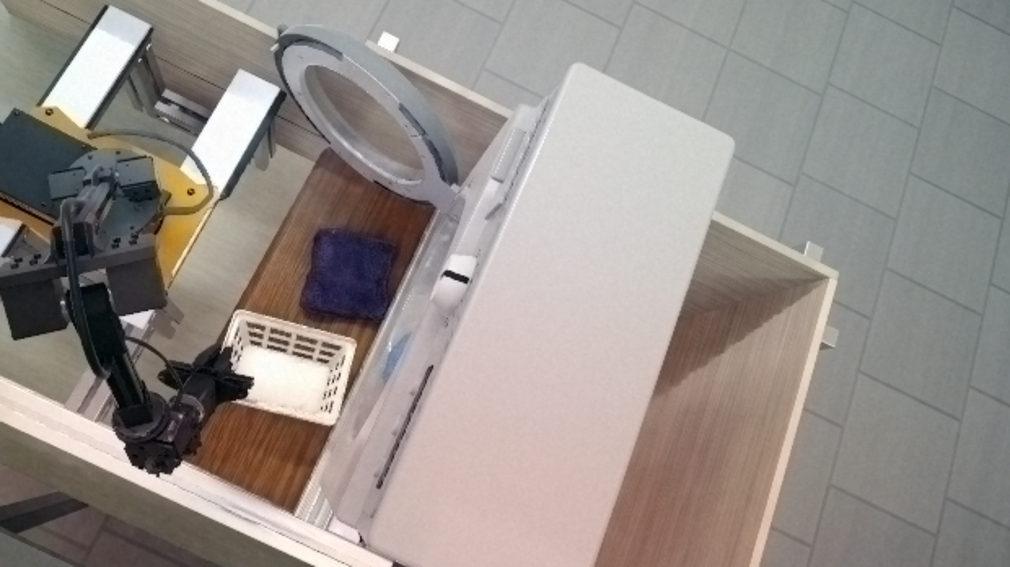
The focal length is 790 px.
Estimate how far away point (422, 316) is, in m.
0.635
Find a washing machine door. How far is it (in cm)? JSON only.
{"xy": [368, 124], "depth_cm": 83.8}
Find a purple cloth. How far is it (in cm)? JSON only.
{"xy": [360, 277], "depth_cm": 100.9}
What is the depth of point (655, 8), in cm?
224.3
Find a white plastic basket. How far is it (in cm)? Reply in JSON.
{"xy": [292, 398], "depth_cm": 94.3}
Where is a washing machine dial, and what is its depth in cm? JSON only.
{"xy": [447, 297], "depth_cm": 57.6}
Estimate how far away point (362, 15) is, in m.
2.085
